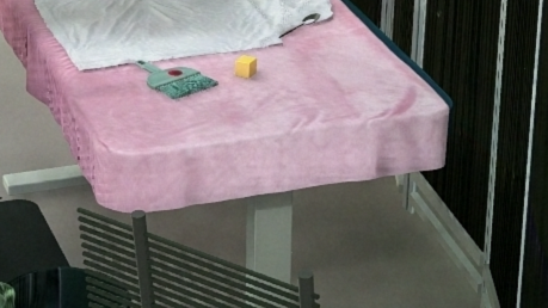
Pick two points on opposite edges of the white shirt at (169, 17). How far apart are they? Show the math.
True size ≈ 60.7 cm
Endpoints: (51, 31), (329, 0)
Size in the image = √((329 - 51)² + (31 - 0)²) = 280 px
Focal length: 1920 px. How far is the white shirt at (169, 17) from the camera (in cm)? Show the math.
Distance = focal length · true size / size in the image = 1920 · 60.7 / 280 = 416.2 cm
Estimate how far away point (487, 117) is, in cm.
420.7
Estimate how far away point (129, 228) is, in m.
2.870
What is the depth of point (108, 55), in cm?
390.1
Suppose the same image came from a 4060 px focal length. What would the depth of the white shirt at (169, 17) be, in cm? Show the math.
Distance = focal length · true size / size in the image = 4060 · 60.7 / 280 = 880.1 cm
